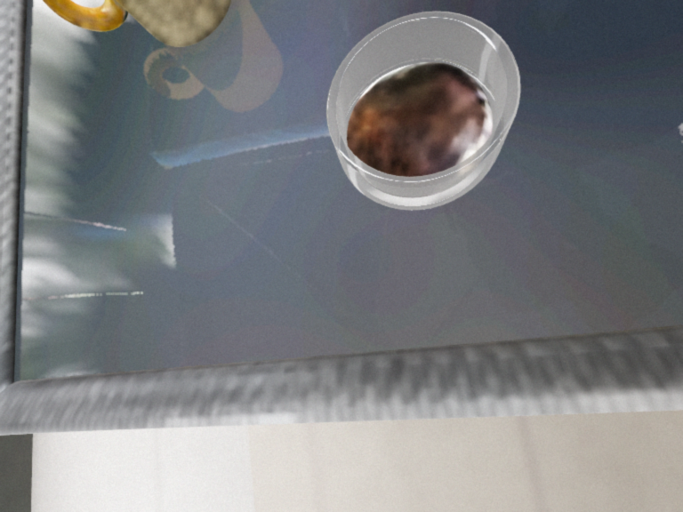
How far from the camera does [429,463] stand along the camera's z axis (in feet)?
2.642

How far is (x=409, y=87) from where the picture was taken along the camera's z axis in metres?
0.182

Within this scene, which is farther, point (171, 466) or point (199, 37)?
point (171, 466)

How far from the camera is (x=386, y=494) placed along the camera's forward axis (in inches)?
32.41

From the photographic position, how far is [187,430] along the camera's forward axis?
1000 millimetres

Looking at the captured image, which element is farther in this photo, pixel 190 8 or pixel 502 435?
pixel 502 435

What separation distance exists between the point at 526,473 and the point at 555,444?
0.105 m

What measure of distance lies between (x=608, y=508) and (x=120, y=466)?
151.3cm

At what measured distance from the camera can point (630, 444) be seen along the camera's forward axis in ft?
2.308

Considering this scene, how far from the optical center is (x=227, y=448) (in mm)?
957

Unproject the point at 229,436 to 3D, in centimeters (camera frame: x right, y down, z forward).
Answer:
(-37.7, 60.4, 96.0)

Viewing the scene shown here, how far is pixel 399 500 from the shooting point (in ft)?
2.667

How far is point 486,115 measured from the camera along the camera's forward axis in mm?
173

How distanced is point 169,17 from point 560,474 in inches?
44.72

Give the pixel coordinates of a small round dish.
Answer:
[436, 127]

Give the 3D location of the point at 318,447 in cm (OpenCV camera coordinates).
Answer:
(-7.0, 59.2, 88.4)

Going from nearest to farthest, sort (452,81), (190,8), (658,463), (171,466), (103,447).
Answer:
(452,81) < (190,8) < (658,463) < (171,466) < (103,447)

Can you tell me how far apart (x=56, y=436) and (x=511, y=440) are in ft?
5.396
